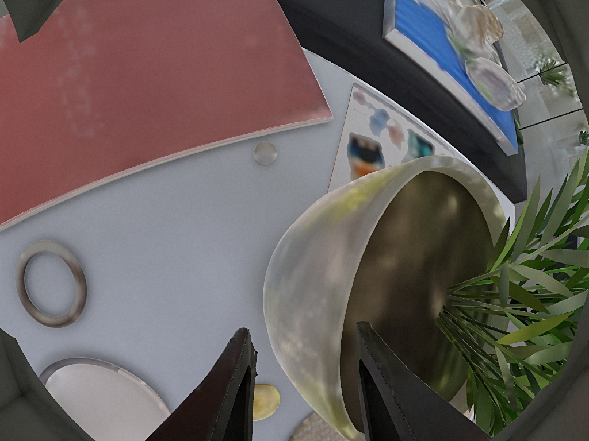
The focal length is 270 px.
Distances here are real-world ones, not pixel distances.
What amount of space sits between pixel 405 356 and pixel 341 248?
0.08m

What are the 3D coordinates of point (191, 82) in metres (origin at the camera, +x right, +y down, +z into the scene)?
(-0.091, -0.122, 0.202)

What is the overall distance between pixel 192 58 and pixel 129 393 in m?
0.30

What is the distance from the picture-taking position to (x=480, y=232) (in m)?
0.16

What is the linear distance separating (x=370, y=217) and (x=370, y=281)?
0.03m

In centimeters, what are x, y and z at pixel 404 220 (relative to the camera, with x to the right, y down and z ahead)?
(5.5, 0.0, 12.7)

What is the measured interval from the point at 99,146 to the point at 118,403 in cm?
21.9

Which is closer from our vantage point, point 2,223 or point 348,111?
point 2,223

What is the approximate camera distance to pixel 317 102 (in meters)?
0.25

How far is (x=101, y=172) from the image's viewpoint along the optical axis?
0.554ft

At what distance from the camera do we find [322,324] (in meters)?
0.09

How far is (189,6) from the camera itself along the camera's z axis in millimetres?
202

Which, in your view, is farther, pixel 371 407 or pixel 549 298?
pixel 549 298

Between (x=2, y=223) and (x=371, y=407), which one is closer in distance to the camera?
(x=371, y=407)

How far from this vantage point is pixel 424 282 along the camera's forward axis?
131 millimetres

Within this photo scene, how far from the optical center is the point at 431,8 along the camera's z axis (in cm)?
42.2

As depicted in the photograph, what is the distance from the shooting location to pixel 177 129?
0.644ft
